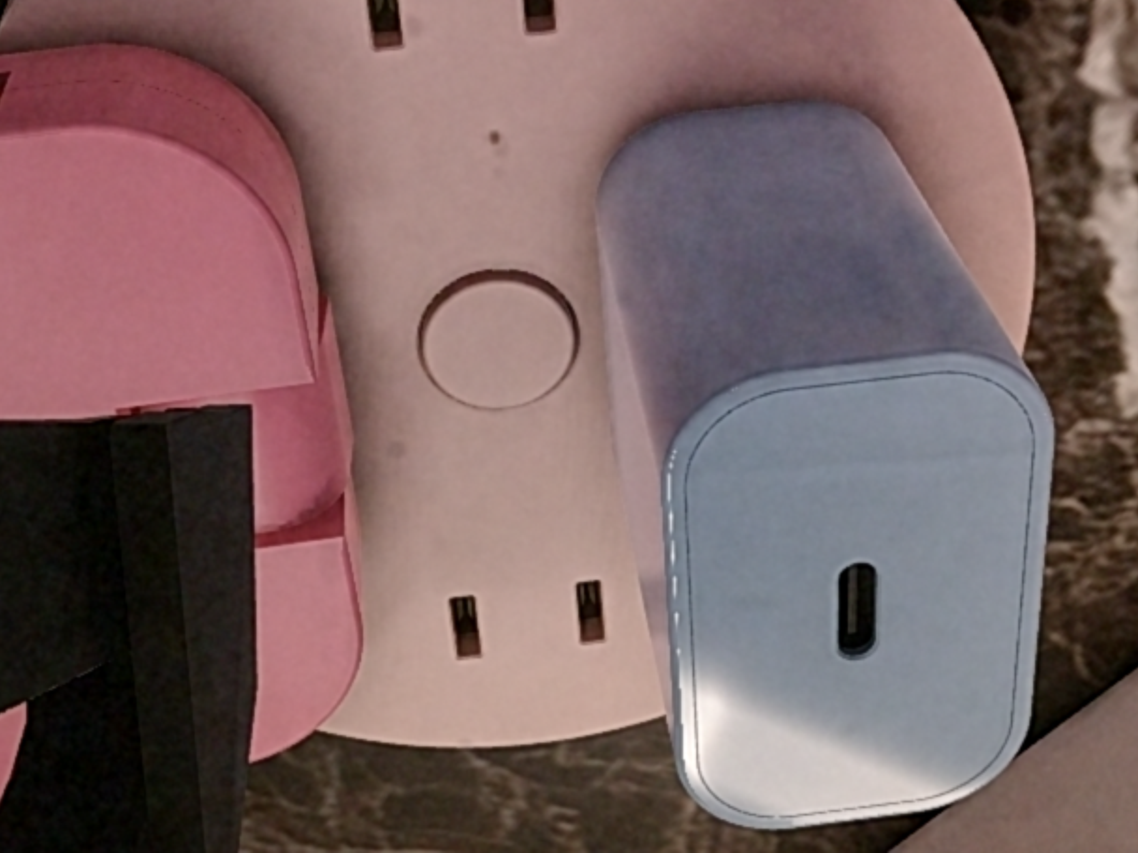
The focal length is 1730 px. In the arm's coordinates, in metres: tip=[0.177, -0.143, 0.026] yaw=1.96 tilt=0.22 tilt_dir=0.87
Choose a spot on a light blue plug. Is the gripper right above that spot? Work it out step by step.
Light blue plug: at (880, 614)
Spot straight below the gripper: (632, 53)
Gap right in the image ≈ 0.013 m
Gap up in the image ≈ -0.027 m
Image right, in the arm's axes = (cos(yaw), sin(yaw)) = (cos(1.96), sin(1.96)) = (-0.379, 0.925)
Image up, in the arm's axes = (-sin(yaw), cos(yaw)) = (-0.925, -0.379)
Move = gap right · image right + gap up · image up = 0.013 · (-0.379, 0.925) + (-0.027) · (-0.925, -0.379) = (0.020, 0.022) m
Target = tip + move = (0.177, -0.143) + (0.020, 0.022) = (0.197, -0.121) m
Distance to move = √(0.020² + 0.022²) = 0.030 m
Lined up (within 0.02 m)? 0.030 ≥ 0.02, so no
